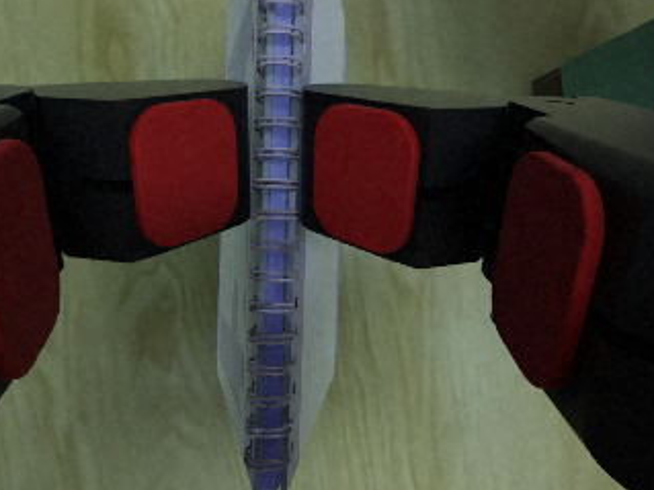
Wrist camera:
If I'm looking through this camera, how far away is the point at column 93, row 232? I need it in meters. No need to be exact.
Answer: 0.12 m
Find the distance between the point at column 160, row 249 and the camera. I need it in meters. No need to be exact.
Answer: 0.13 m
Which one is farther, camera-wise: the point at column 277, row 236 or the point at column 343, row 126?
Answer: The point at column 277, row 236
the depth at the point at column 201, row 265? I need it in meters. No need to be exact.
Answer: 0.35 m
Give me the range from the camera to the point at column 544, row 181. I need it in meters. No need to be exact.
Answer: 0.08 m
